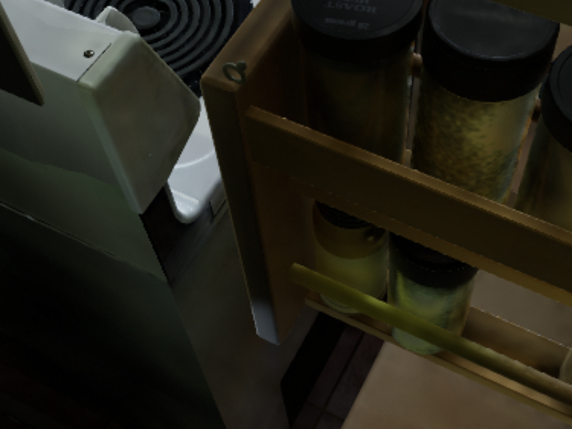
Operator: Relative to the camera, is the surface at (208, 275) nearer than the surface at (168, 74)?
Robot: No
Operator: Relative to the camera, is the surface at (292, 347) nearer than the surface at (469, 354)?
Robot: No
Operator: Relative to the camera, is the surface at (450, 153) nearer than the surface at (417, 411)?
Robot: Yes
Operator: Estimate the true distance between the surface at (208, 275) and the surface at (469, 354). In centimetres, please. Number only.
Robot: 48.7
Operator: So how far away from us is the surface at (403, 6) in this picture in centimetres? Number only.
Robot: 30.2
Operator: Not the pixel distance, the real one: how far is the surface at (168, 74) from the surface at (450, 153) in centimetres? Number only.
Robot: 34.2
